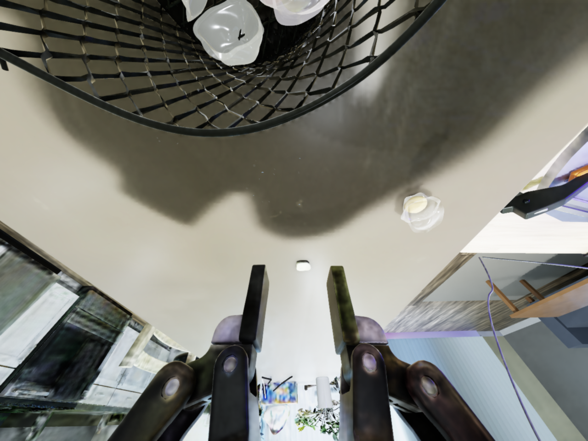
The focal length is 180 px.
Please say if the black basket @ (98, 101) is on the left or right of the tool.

left

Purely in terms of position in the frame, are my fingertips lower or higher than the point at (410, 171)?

lower

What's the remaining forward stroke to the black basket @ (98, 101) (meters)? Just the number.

0.012

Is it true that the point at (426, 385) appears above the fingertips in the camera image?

no

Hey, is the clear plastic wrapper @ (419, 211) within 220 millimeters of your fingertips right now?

yes

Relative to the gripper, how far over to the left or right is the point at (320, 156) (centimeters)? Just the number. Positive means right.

+2.4

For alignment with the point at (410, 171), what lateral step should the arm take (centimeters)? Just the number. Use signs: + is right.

+12.4

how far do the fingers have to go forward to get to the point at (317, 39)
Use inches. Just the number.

2.5

